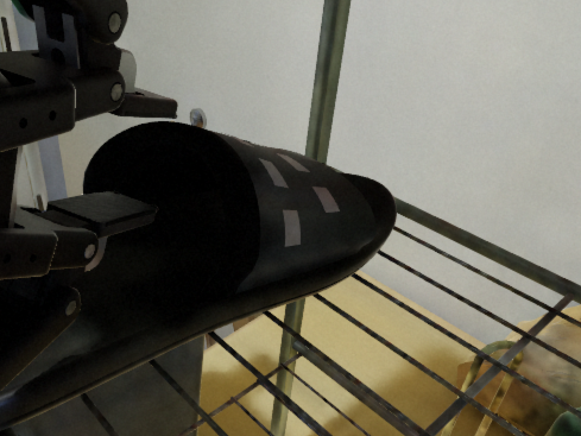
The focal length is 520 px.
### Find the distance between point (174,96) and the camera. Give it in metres.
Roughly 1.30 metres

### Point (58,417) — depth? Give it in metres.
Roughly 0.36 metres

### So which is further, point (525,8) or point (400,48)?
Point (400,48)

### How far back from the lens is point (177,88)? Give it in metres.
Roughly 1.28 metres

### Report the depth value at point (24,184). Give it in metres.
Roughly 1.85 metres

